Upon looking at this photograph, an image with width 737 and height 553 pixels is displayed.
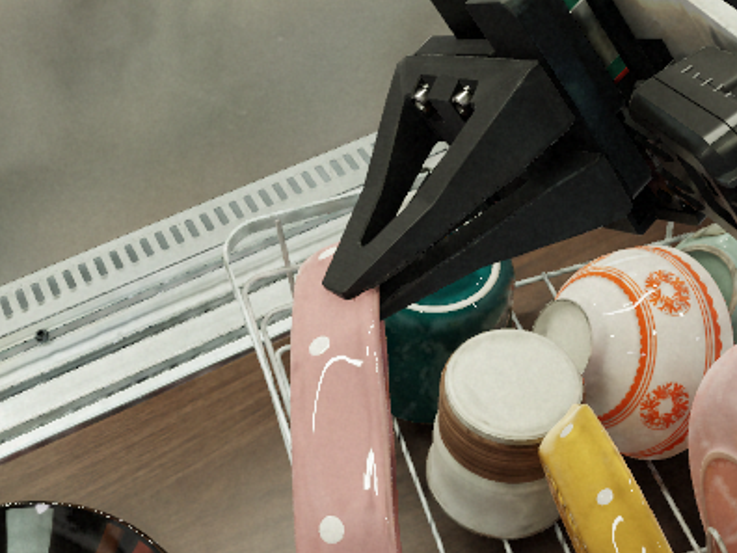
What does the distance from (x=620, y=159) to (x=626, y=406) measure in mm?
277

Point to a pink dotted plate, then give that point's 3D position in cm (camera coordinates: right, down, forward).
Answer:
(326, 505), at (-1.0, 5.6, 27.2)

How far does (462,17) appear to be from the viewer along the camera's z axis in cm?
31.4

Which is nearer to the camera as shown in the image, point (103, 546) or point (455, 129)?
point (455, 129)

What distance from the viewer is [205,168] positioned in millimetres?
790

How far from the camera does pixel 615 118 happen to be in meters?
0.300

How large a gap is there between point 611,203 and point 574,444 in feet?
0.517

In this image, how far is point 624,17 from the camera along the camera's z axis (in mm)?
298

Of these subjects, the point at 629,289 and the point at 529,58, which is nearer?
the point at 529,58

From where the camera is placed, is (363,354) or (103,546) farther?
(103,546)

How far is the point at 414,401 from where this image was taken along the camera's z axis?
1.973 feet

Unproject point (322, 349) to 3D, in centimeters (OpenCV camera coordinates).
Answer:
(-1.2, 1.9, 29.2)

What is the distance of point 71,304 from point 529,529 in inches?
13.12

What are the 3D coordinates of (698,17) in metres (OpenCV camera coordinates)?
(0.079, -0.062, 0.271)

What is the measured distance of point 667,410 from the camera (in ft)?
1.811

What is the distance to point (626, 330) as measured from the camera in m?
0.554

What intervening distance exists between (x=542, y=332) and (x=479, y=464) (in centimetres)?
9.3

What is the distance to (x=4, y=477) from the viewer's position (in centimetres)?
63.9
